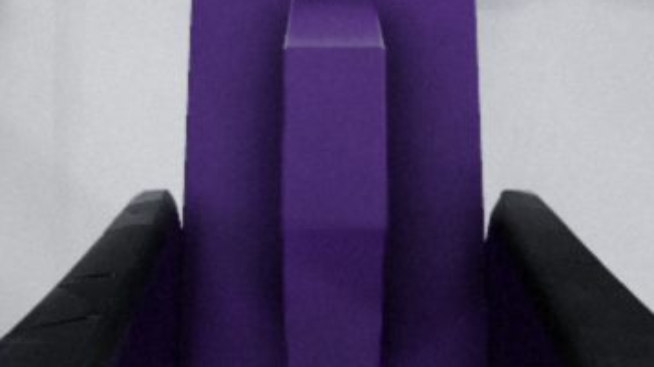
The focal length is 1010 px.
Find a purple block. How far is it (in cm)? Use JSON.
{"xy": [311, 362], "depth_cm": 10.8}
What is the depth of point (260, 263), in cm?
11.6
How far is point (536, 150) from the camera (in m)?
0.177
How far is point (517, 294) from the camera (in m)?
0.099
